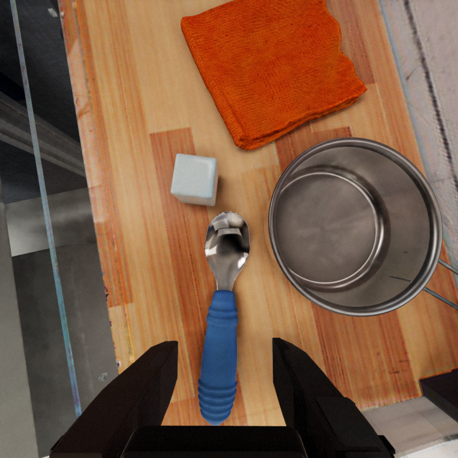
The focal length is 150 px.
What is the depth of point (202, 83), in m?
0.117
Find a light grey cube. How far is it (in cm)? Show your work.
Location: (203, 177)
Edge pixels: (191, 203), (198, 156)
Span in pixels = √((198 − 191)² + (203 − 156)²) = 48 px
Actual span ≈ 3.1 cm
Depth = focal length × actual span ÷ span in pixels = 150 × 3.1 ÷ 48 = 9.7 cm
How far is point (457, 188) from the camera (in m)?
0.104
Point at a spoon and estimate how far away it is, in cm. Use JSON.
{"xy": [221, 328], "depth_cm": 9.2}
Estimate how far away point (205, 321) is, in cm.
10.7
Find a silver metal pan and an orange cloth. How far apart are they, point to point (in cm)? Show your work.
Silver metal pan: at (361, 222), depth ≈ 11.3 cm
Orange cloth: at (242, 65), depth ≈ 11.2 cm
Gap across the image ≈ 14.5 cm
Depth gap = 11.3 − 11.2 = 0.1 cm
Distance = √(gap across the image² + depth gap²) = √(14.5² + 0.1²) = 14.5 cm
